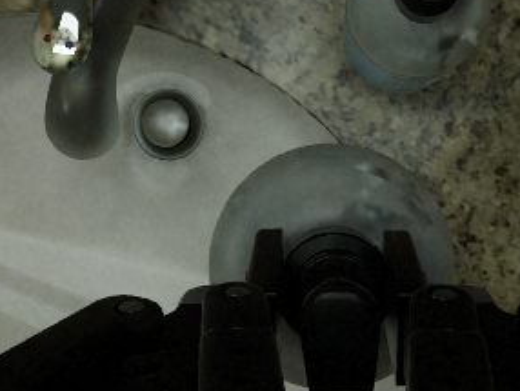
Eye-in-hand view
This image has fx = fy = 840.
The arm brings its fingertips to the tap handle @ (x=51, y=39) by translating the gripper 12.3cm to the left, 3.0cm up and 19.8cm forward.
